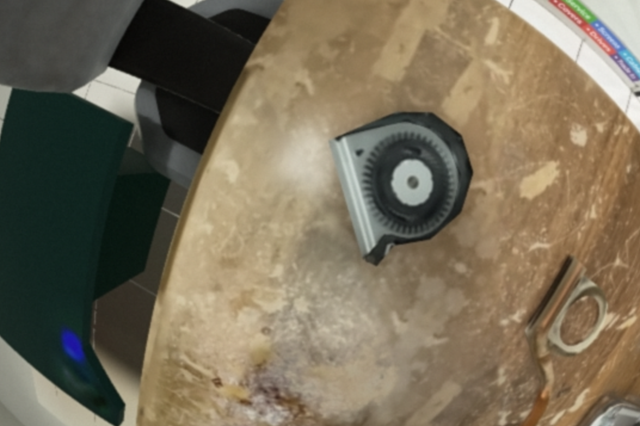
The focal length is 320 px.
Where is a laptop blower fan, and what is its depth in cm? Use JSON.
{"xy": [401, 160], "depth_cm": 11.8}
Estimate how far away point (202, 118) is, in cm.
55.1
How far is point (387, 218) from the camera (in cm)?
12.4
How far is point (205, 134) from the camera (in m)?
0.56
